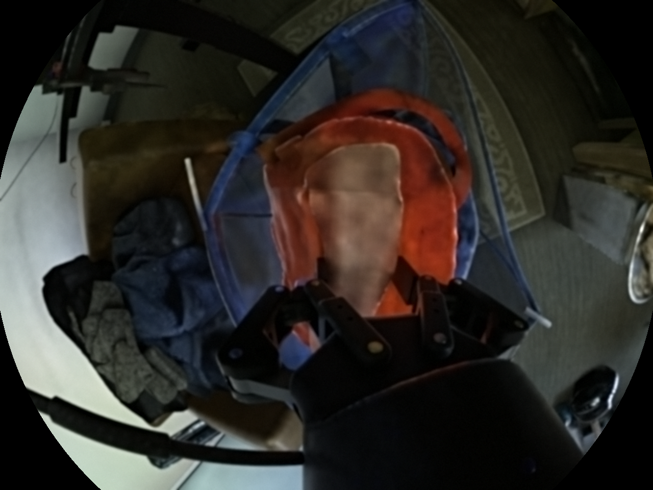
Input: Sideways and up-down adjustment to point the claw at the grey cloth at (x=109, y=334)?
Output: Left: 37.6 cm, down: 14.2 cm.
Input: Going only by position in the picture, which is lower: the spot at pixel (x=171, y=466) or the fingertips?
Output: The spot at pixel (x=171, y=466).
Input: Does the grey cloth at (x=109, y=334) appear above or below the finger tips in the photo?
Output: Below.
